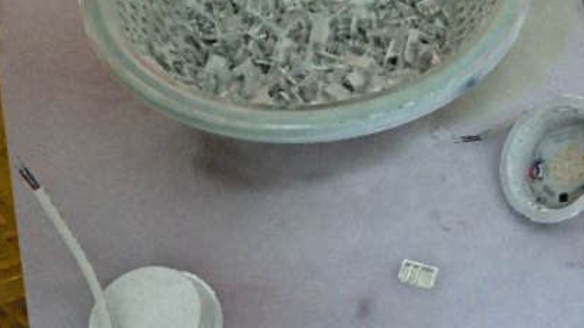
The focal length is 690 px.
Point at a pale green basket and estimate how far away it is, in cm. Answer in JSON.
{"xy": [161, 82], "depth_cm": 35.1}
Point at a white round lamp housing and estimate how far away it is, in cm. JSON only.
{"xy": [159, 315], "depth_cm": 36.4}
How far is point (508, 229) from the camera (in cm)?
40.6
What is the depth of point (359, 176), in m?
0.429
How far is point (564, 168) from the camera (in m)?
0.406
